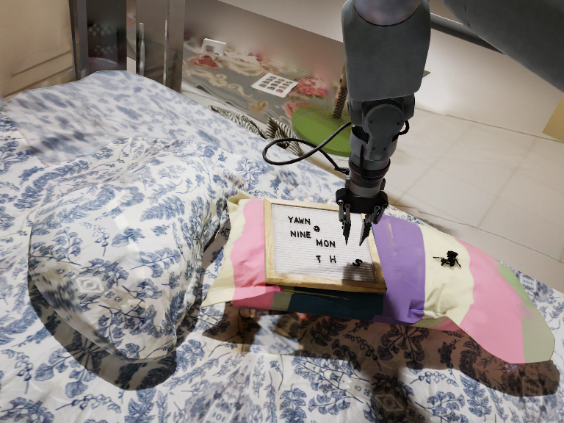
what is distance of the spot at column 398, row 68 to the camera 0.593 m
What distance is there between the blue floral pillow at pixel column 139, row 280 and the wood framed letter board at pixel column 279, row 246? 0.270 m
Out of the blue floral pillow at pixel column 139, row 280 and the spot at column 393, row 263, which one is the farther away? the spot at column 393, row 263
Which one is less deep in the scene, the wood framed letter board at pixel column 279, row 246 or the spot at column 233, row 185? the wood framed letter board at pixel column 279, row 246
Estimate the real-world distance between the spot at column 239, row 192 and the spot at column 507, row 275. 0.612 m
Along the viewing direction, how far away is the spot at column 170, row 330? 0.848 m
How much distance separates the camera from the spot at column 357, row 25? 0.537 m
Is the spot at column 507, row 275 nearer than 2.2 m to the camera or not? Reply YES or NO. YES
